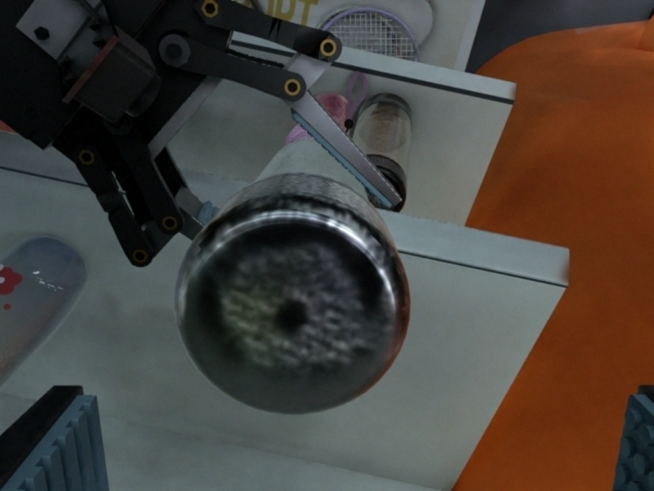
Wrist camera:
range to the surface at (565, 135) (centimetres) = 85.1
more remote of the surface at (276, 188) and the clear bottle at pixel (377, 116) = clear bottle at pixel (377, 116)
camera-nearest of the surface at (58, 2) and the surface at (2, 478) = surface at (2, 478)
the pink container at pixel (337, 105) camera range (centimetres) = 69.2
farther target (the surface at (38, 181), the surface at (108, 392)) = surface at (108, 392)
